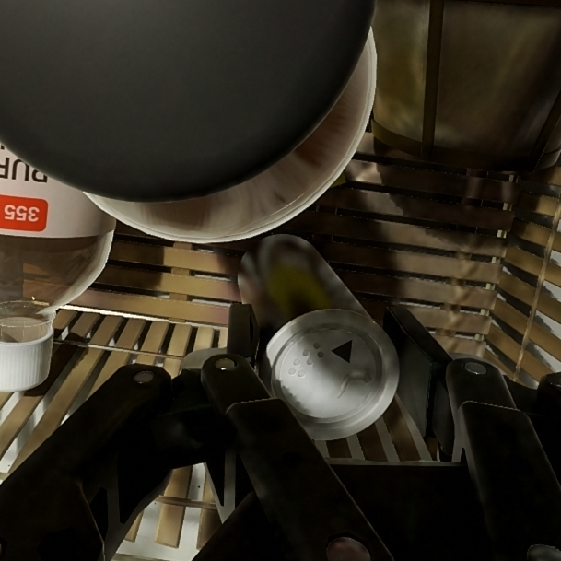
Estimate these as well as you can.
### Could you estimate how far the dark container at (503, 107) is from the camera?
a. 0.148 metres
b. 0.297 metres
a

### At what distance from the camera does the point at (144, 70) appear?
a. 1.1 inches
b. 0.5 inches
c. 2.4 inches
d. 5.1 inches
a

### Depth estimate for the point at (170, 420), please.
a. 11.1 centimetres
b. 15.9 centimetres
a

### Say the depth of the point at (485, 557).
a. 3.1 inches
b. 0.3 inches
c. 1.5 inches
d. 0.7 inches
a

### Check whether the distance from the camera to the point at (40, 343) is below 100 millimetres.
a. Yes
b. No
b

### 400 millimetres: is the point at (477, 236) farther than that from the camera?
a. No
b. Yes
a

